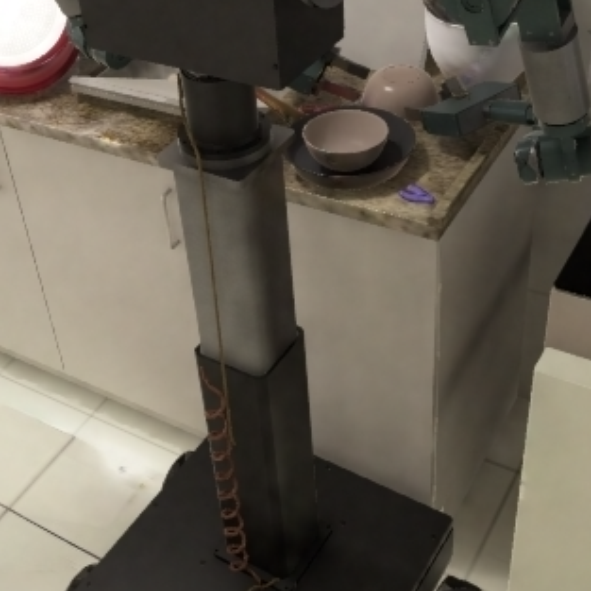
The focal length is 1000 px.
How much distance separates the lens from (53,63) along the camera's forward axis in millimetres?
2016

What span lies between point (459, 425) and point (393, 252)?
0.570m

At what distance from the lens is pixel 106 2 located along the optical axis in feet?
4.127

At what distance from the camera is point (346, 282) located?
186.9cm

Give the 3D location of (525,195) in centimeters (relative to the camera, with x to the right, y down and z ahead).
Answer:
(48.1, -21.3, 215.4)

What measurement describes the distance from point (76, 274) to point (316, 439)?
66.4cm

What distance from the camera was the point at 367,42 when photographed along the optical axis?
6.628ft

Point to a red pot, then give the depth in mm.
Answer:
(10, 12), 1978 mm

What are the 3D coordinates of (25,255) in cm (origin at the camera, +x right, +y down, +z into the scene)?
(-65.2, -9.4, 236.4)

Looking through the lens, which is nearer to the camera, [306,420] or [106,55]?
[106,55]

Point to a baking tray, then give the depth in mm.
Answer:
[151, 85], 2127 mm

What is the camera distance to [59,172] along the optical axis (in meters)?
2.101

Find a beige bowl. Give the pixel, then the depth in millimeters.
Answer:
(355, 138), 1819 millimeters

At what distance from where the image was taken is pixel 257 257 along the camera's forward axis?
1476 millimetres

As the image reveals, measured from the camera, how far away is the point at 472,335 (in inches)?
81.78

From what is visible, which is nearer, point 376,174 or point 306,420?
point 376,174

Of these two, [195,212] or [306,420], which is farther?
[306,420]

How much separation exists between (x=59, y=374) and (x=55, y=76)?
98.5cm

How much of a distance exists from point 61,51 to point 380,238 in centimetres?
78.8

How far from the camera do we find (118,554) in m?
2.012
